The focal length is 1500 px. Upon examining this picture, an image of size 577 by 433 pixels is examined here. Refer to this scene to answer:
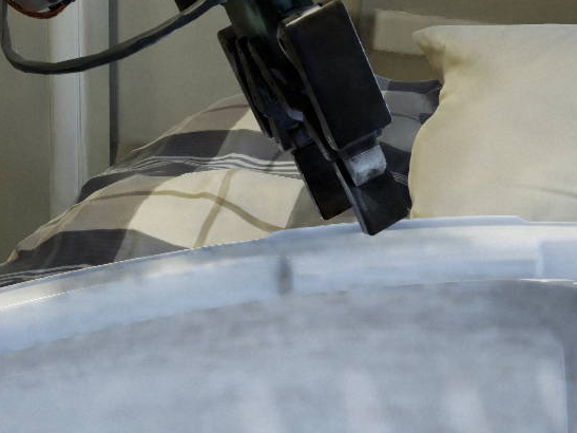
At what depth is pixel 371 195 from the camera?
2.153 ft

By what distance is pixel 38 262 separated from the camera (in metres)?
1.560

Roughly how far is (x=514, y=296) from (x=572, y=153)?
17.34 inches

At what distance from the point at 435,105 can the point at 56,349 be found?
1030mm

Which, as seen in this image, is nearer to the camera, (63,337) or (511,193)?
(63,337)

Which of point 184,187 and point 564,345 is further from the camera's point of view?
point 184,187

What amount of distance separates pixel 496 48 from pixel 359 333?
2.420 feet

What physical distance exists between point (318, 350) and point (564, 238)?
27.1 cm

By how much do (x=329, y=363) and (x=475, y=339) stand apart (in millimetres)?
99

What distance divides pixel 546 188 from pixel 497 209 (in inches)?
1.92

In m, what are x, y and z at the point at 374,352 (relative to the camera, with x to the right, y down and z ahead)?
(0.055, 0.087, 0.964)

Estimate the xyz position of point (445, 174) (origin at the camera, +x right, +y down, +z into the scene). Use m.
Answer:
(0.150, -0.040, 1.439)

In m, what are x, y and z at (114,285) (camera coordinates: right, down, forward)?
(-0.077, 0.031, 0.662)

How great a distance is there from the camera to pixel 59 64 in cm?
52.5

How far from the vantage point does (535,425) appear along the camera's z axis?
3.291 ft

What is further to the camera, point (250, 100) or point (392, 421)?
point (392, 421)

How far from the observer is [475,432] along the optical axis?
0.993m

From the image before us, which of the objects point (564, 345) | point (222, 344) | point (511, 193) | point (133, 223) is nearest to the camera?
point (222, 344)

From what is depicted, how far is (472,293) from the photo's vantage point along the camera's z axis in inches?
38.73

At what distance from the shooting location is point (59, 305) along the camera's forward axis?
655 millimetres

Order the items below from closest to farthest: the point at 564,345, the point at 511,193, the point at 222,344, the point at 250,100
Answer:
the point at 250,100 < the point at 222,344 < the point at 564,345 < the point at 511,193

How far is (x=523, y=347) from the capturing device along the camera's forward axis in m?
0.992

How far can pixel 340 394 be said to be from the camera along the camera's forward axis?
37.96 inches
